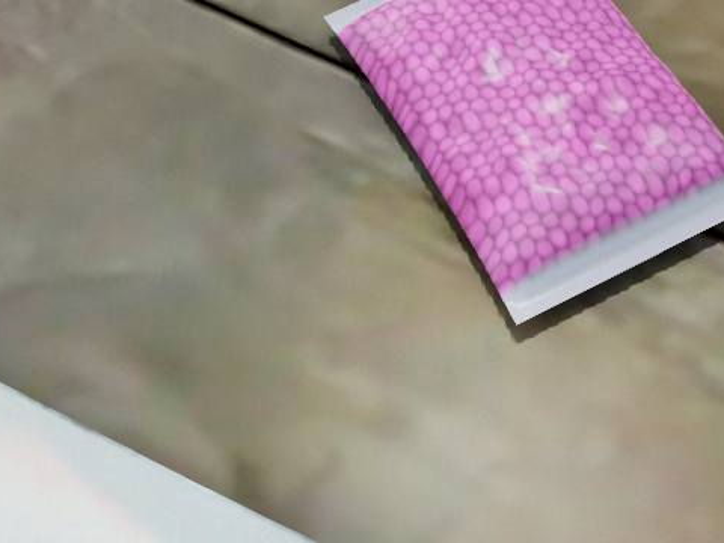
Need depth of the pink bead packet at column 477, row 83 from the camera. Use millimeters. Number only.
170
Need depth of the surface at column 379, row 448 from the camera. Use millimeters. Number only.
158
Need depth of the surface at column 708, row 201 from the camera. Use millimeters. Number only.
164
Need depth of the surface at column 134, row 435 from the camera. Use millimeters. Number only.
163
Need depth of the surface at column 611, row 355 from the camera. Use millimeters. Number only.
160
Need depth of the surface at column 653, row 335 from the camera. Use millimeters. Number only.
161
